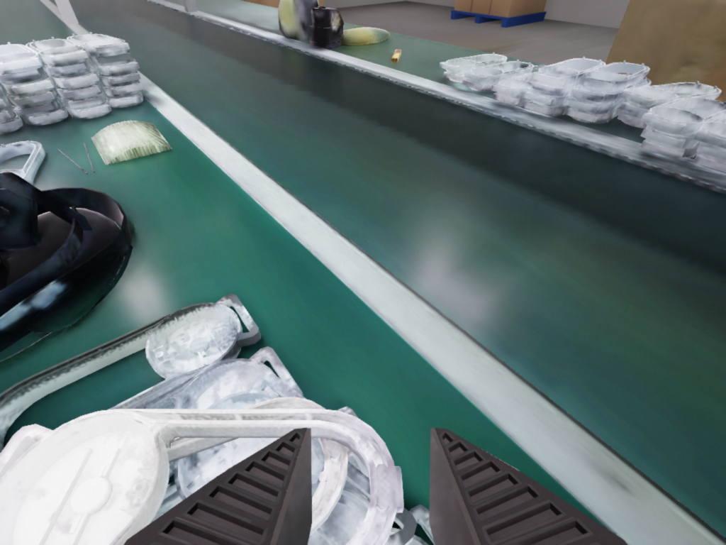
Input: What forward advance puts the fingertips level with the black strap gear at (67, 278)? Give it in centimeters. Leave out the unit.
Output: 20
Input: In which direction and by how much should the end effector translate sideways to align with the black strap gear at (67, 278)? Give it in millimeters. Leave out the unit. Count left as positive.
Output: +242
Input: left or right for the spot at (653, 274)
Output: right
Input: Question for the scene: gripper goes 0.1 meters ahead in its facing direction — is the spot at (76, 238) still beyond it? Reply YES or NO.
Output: YES
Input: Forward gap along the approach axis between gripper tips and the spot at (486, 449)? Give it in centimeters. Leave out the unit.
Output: 11
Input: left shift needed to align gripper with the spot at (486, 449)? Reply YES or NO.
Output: NO
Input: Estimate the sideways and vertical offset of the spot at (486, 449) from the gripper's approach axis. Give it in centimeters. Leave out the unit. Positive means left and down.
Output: [-7, +6]
